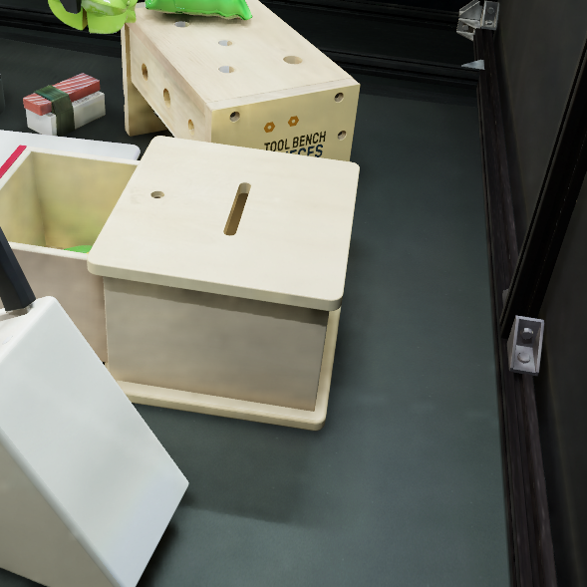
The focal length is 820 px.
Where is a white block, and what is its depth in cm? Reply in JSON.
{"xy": [59, 487], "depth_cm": 38.3}
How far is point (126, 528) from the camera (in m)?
0.41
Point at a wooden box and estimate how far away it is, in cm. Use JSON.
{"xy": [245, 325], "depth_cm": 49.3}
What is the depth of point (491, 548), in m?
0.47
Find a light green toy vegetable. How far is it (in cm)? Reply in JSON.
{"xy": [101, 4], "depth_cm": 60.5}
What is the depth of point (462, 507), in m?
0.49
